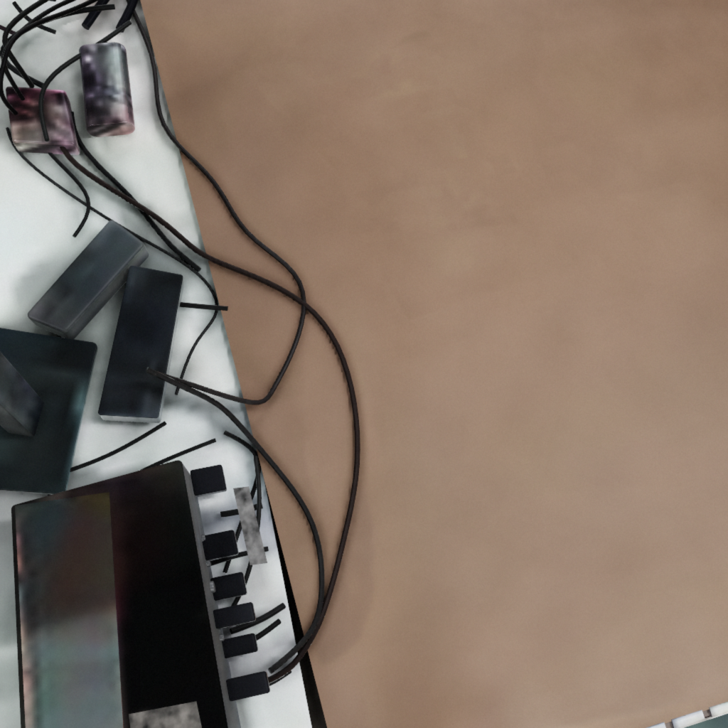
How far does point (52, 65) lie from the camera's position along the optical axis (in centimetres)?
103.3

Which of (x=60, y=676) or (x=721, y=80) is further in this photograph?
(x=721, y=80)

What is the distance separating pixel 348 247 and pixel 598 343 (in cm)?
28.4

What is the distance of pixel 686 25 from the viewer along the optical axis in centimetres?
111.6

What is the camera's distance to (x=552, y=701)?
875 millimetres

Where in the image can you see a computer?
[115,599]

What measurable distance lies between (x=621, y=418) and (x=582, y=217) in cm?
22.8

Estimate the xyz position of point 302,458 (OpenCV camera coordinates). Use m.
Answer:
(-0.061, 0.093, 0.921)

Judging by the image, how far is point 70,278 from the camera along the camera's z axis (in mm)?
935

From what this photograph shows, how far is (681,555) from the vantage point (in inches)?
36.50

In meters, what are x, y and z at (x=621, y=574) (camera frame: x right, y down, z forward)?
(0.254, 0.207, 0.916)

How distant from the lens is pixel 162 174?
1.01 meters

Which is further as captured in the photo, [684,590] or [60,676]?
[684,590]

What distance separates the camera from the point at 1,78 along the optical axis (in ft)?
3.09

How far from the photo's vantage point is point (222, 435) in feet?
3.05

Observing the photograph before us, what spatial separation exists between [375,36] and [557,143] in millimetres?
243

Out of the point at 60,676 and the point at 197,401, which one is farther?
the point at 197,401

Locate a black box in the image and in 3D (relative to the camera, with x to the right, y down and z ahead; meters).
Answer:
[143,390], at (-0.215, 0.026, 0.907)

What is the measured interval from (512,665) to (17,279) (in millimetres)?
626
